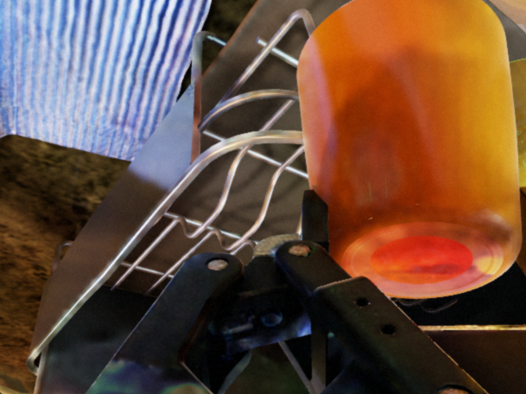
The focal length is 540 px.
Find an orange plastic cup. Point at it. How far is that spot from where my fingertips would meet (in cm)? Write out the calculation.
Where the fingertips would meet: pixel (415, 212), depth ≈ 17.4 cm
Orange plastic cup: pixel (437, 204), depth ≈ 13.6 cm
Forward = object depth − fingertip depth = 13.6 − 17.4 = -3.8 cm
Right of the fingertips ≈ -0.3 cm
Down from the fingertips ≈ -0.1 cm
Distance = √(forward² + right² + down²) = √((-3.8)² + (-0.3)² + (-0.1)²) = 3.8 cm
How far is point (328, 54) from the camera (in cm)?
17.3
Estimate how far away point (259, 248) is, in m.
0.14
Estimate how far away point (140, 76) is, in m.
0.34
